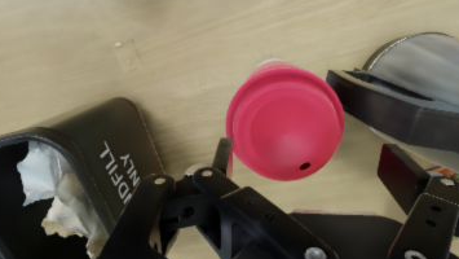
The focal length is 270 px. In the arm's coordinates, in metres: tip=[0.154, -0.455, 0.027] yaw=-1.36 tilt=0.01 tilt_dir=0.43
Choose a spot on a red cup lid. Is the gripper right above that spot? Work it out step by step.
Red cup lid: at (305, 135)
Spot straight below the gripper: (295, 124)
Error right in the image ≈ 0.009 m
Error up in the image ≈ -0.008 m
Image right, in the arm's axes = (cos(yaw), sin(yaw)) = (cos(-1.36), sin(-1.36)) = (0.209, -0.978)
Image up, in the arm's axes = (-sin(yaw), cos(yaw)) = (0.978, 0.209)
Move = error right × image right + error up × image up = 0.009 × (0.209, -0.978) + (-0.008) × (0.978, 0.209) = (-0.006, -0.010) m
Target = tip + move = (0.154, -0.455) + (-0.006, -0.010) = (0.148, -0.465) m
Distance to move = √((-0.006)² + (-0.010)²) = 0.012 m
Lined up (within 0.02 m)? 0.012 < 0.02, so yes
